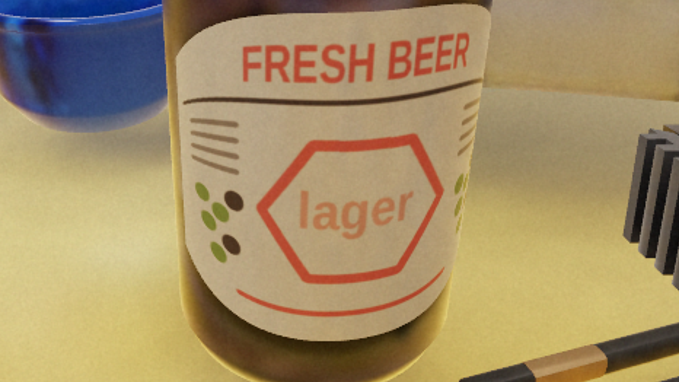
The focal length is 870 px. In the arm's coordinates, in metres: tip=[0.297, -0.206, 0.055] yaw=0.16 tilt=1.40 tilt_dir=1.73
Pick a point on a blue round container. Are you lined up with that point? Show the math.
Blue round container: pixel (108, 60)
Where the gripper would land if lowered straight down: below the picture
Offset right in the picture ≈ -0.046 m
Offset up in the picture ≈ 0.210 m
Picture right, in the arm's axes = (cos(yaw), sin(yaw)) = (cos(0.16), sin(0.16)) = (0.987, 0.159)
Picture up, in the arm's axes = (-sin(yaw), cos(yaw)) = (-0.159, 0.987)
Move = offset right × picture right + offset up × picture up = -0.046 × (0.987, 0.159) + 0.210 × (-0.159, 0.987) = (-0.079, 0.200) m
Goal = tip + move = (0.297, -0.206) + (-0.079, 0.200) = (0.218, -0.006) m
Length of the move = √((-0.079)² + 0.200²) = 0.215 m
Lined up (within 0.02 m)? 0.215 ≥ 0.02, so no
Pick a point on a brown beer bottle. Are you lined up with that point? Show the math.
Brown beer bottle: pixel (343, 101)
Where the gripper would land if lowered straight down: below the picture
Offset right in the picture ≈ 0.021 m
Offset up in the picture ≈ 0.072 m
Picture right, in the arm's axes = (cos(yaw), sin(yaw)) = (cos(0.16), sin(0.16)) = (0.987, 0.159)
Picture up, in the arm's axes = (-sin(yaw), cos(yaw)) = (-0.159, 0.987)
Move = offset right × picture right + offset up × picture up = 0.021 × (0.987, 0.159) + 0.072 × (-0.159, 0.987) = (0.009, 0.074) m
Goal = tip + move = (0.297, -0.206) + (0.009, 0.074) = (0.306, -0.132) m
Length of the move = √(0.009² + 0.074²) = 0.075 m
Lined up (within 0.02 m)? 0.075 ≥ 0.02, so no
